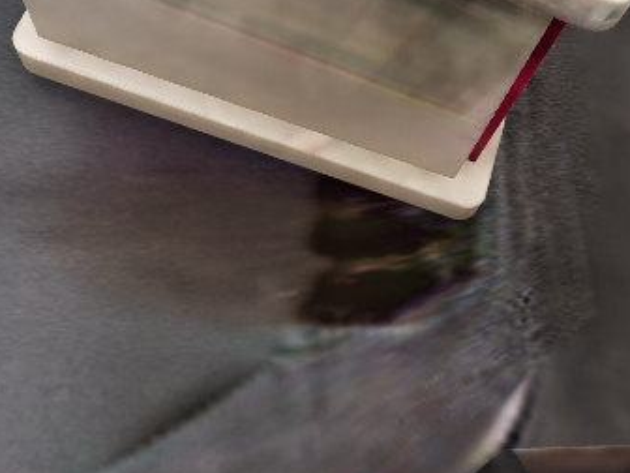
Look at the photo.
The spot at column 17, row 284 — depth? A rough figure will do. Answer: 0.22m
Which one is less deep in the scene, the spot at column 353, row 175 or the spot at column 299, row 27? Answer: the spot at column 299, row 27
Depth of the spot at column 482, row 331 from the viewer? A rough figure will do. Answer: 0.23m
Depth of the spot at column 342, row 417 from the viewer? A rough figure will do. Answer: 0.21m
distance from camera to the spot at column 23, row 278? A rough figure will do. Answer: 0.22m
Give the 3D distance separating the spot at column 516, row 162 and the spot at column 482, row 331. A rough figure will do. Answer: 0.06m
